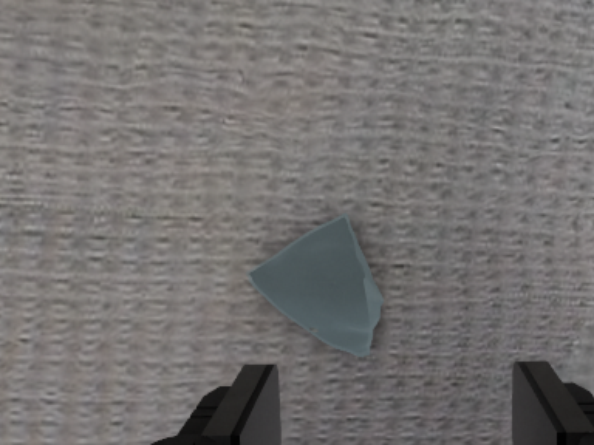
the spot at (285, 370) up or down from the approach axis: down
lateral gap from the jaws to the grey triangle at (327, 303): 0.023 metres left
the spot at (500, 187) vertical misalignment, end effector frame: 0.035 metres up
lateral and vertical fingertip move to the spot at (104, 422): 0.111 metres left, 0.053 metres down
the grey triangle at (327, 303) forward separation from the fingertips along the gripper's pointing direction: 0.096 metres
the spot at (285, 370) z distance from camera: 0.270 metres
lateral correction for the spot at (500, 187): 0.044 metres right
